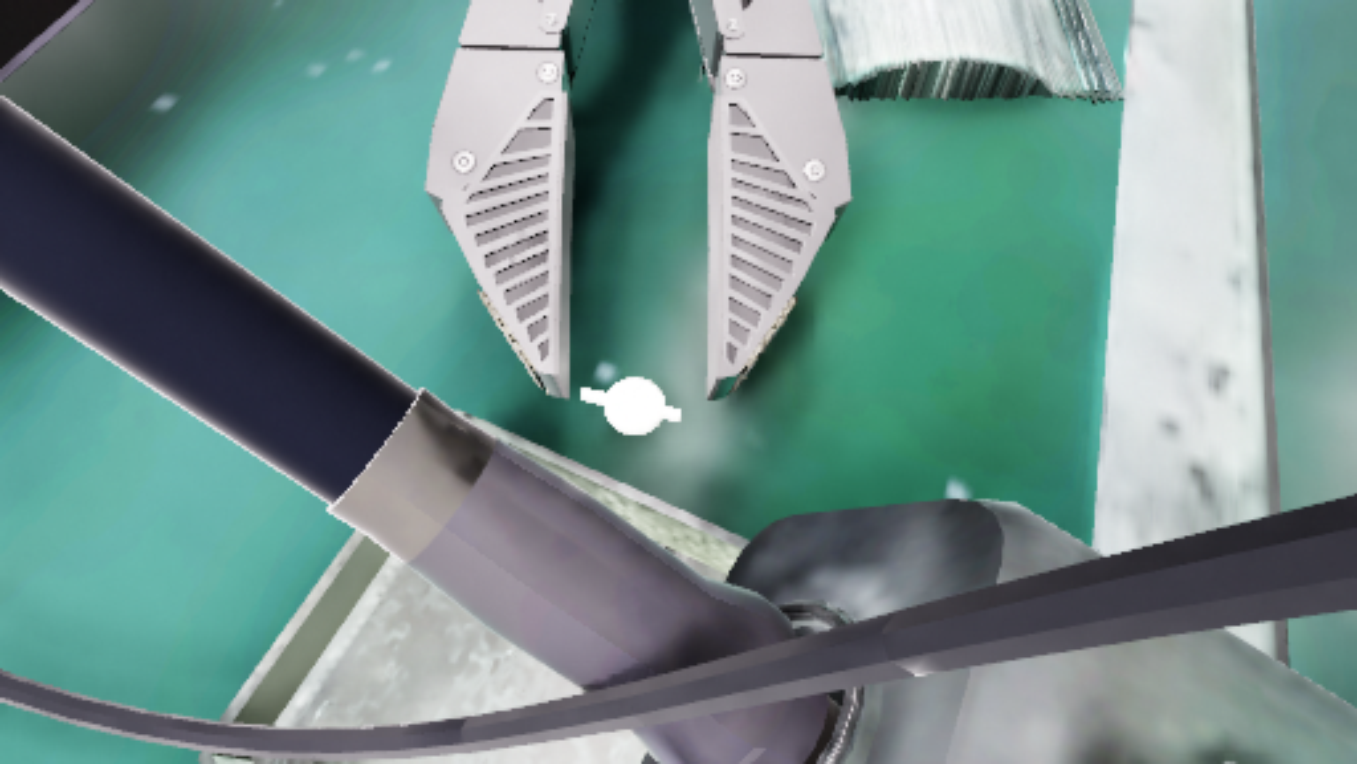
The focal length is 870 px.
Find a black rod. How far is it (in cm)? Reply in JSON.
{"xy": [168, 306], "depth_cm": 8.4}
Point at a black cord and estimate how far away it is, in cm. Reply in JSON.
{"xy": [1270, 555], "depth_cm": 3.8}
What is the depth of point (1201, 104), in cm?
28.2
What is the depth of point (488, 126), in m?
0.192
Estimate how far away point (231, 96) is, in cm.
26.6
